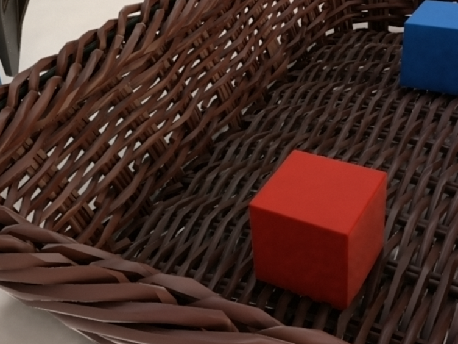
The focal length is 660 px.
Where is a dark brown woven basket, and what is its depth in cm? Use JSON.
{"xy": [146, 292], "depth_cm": 12.2}
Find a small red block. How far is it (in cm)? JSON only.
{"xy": [290, 218], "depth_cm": 17.5}
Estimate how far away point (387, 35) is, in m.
0.336
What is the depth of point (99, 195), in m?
0.226
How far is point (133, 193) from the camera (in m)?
0.235
